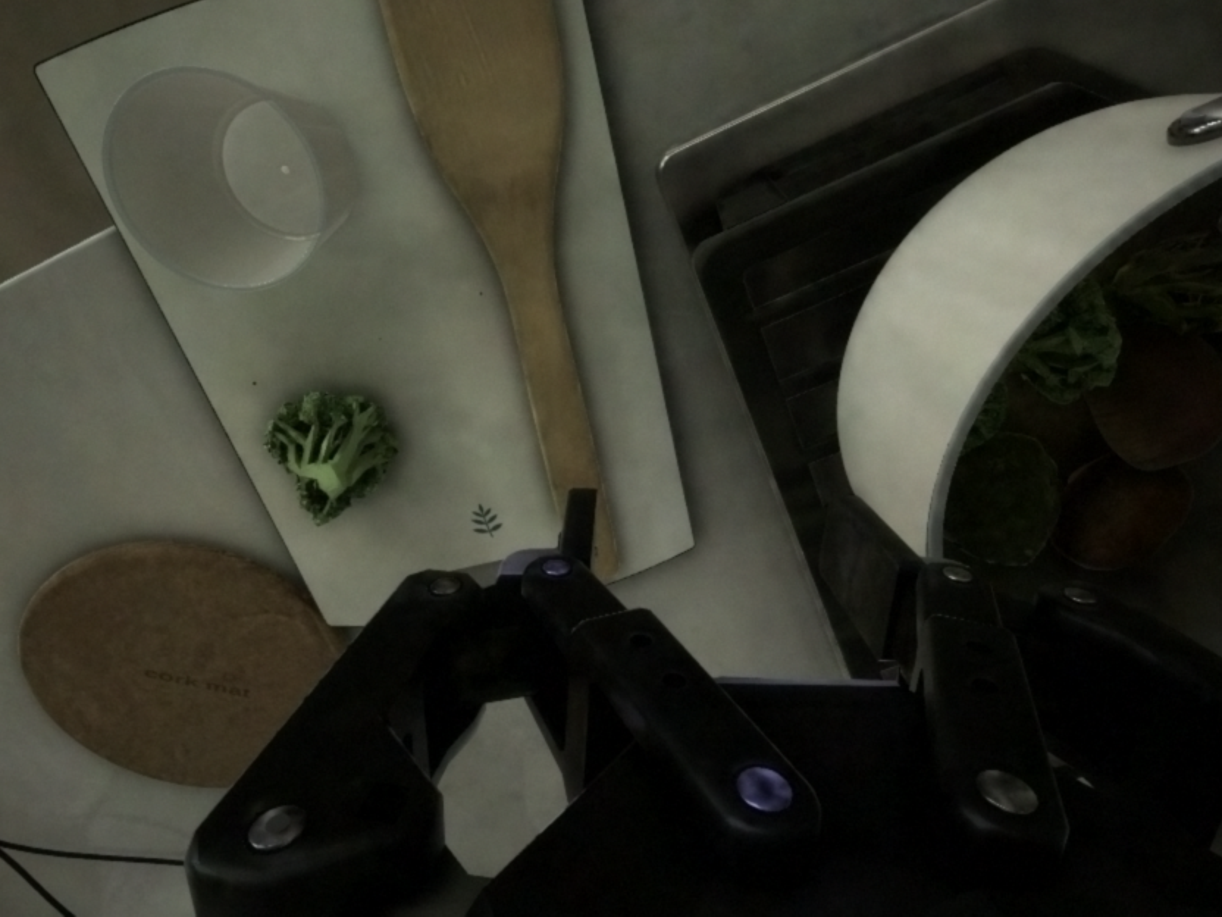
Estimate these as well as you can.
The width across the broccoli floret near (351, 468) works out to 53 mm.
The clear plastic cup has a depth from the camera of 283 mm.
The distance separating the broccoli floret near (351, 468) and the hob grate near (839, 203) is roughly 237 mm.
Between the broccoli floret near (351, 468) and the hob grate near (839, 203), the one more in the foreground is the hob grate.
